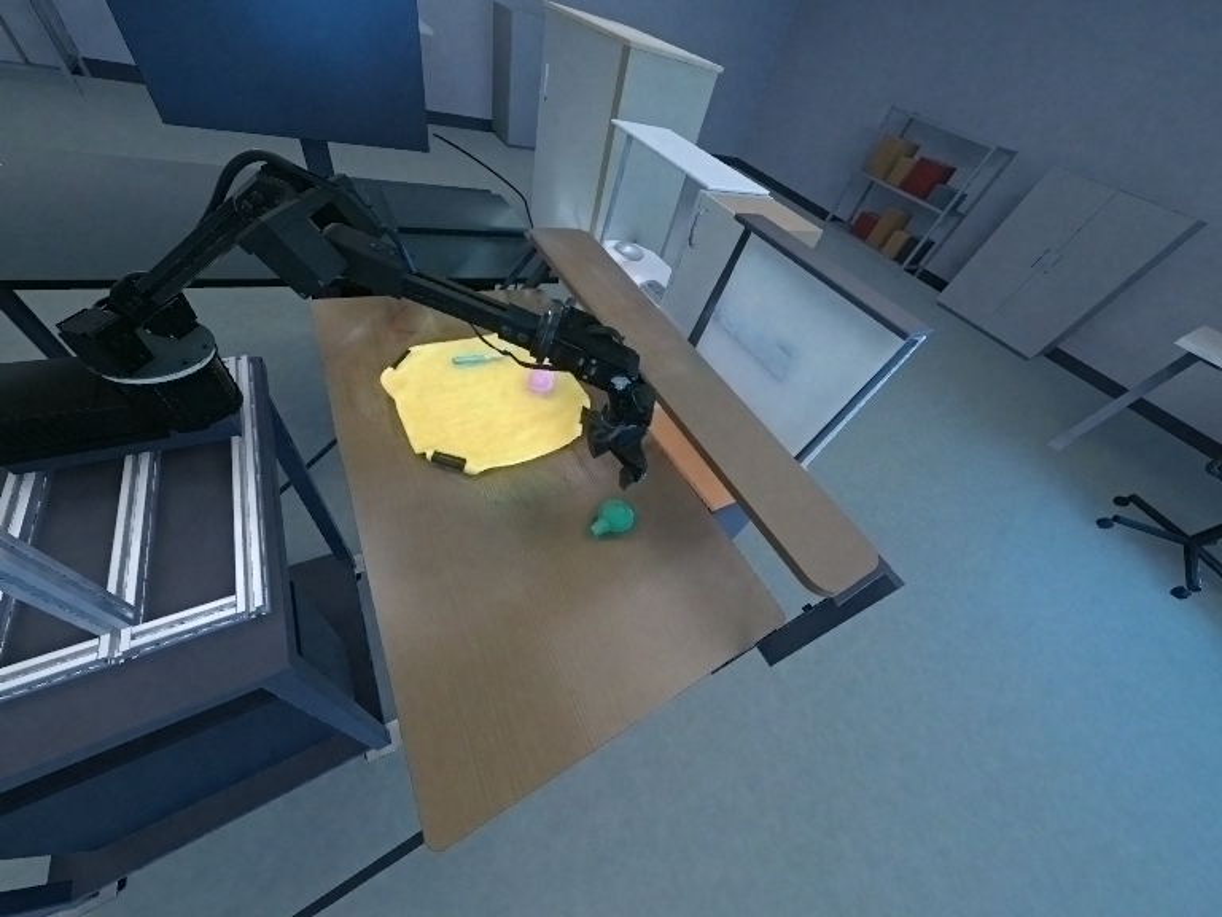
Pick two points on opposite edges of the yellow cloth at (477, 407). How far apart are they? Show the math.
Actual size ≈ 29.9 cm
Edges: (383, 372), (567, 442)
Apparent size = √((567 - 383)² + (442 - 372)²) = 197 px
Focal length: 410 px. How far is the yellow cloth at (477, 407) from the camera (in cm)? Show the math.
Depth = focal length × actual size / apparent size = 410 × 29.9 / 197 = 62.2 cm
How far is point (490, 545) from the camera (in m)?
0.494
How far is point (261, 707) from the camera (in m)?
0.540
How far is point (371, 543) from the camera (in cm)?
46.3
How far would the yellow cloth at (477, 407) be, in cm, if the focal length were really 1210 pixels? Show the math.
Depth = focal length × actual size / apparent size = 1210 × 29.9 / 197 = 183.6 cm
